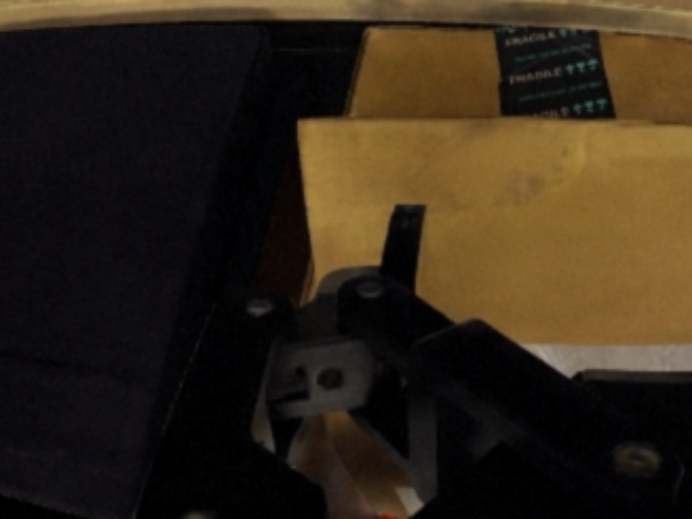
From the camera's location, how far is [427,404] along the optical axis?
0.097 m

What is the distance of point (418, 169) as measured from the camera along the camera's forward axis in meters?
0.250

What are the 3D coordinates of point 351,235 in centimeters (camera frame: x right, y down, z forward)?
(0.2, -1.0, 27.3)

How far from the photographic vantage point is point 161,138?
0.384 m

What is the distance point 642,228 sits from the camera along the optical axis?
0.806 ft

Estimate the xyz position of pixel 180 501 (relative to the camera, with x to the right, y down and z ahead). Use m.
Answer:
(-0.020, 0.029, 0.076)

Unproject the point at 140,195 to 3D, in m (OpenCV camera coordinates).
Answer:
(-0.113, -0.033, 0.361)

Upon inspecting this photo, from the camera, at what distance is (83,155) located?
382 millimetres

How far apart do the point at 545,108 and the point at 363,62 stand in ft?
0.381

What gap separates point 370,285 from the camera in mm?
117

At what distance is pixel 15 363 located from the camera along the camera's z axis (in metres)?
0.303

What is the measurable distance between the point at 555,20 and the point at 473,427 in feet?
1.383

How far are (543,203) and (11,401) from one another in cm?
25.4

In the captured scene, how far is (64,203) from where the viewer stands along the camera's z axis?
362mm

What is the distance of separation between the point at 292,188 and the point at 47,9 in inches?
11.11

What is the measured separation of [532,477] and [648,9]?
44.6 centimetres

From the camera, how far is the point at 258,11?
0.486 m
